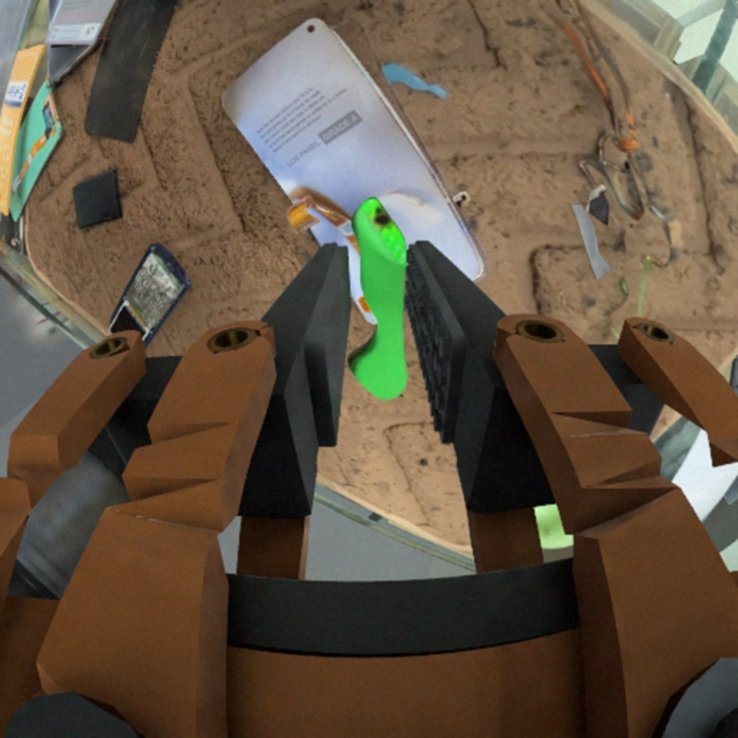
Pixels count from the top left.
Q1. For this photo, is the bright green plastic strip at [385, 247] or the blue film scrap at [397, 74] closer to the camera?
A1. Pretty sure it's the bright green plastic strip.

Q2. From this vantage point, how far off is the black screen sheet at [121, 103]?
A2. Approximately 0.172 m.

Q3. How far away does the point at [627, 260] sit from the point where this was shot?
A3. 0.160 m, roughly.

